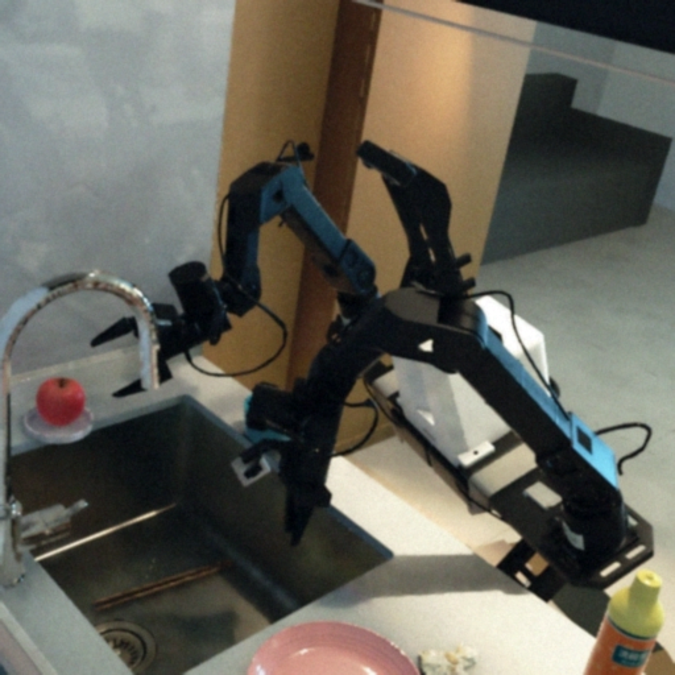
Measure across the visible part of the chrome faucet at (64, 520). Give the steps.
Actual span ≈ 3.7 cm
Endpoints: (59, 505), (69, 533)
Apparent span = √((69 − 59)² + (533 − 505)²) = 30 px
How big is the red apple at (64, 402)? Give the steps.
Actual span ≈ 7.2 cm
Endpoints: (35, 402), (85, 402)
Apparent span = 85 − 35 = 50 px
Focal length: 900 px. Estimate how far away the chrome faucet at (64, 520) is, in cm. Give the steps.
Depth = focal length × actual span / apparent span = 900 × 3.7 / 30 = 111.0 cm
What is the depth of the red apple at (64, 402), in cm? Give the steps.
Depth = focal length × actual span / apparent span = 900 × 7.2 / 50 = 129.6 cm
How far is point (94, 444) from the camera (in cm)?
143.5
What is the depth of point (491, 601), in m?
1.179
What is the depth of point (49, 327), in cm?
142.9
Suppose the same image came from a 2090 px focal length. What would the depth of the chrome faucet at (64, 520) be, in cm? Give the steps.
Depth = focal length × actual span / apparent span = 2090 × 3.7 / 30 = 257.8 cm
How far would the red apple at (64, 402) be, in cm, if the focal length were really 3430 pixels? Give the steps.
Depth = focal length × actual span / apparent span = 3430 × 7.2 / 50 = 493.9 cm
